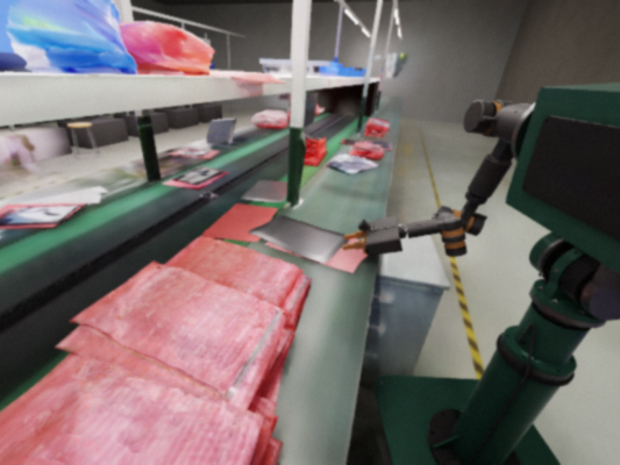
Of the spot at (475, 384) and the flat pink sheet near (341, 258), the one in front from the camera's view is the flat pink sheet near (341, 258).
The distance between the camera and the pinkish-red padded pouch near (172, 320) comes out to 45.0 cm.
In the real scene, the flat pink sheet near (341, 258) and the pinkish-red padded pouch near (172, 320) are separated by 53.2 cm, point to point.
